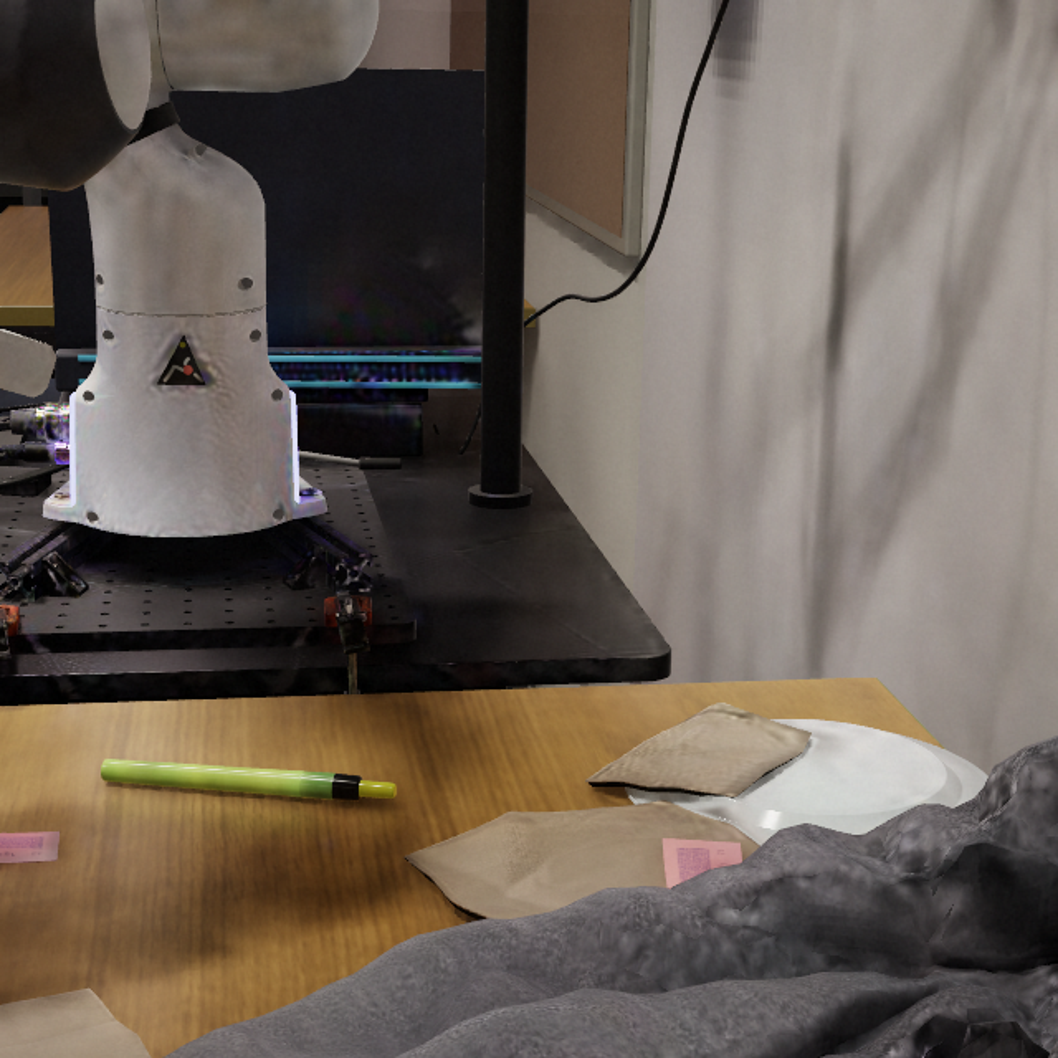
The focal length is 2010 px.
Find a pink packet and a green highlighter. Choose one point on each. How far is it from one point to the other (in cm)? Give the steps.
Pink packet: pixel (9, 850), depth: about 93.0 cm
Green highlighter: pixel (336, 782), depth: about 99.3 cm
Difference across the image: about 14.7 cm
Depth difference = 99.3 - 93.0 = 6.3 cm
Distance = sqrt(difference across the image^2 + depth difference^2) = sqrt(14.7^2 + 6.3^2) = 16.0 cm
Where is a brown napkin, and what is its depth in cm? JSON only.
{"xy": [708, 759], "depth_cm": 101.5}
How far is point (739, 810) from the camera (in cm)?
96.7
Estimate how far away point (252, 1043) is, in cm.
72.5
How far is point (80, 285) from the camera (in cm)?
170.5
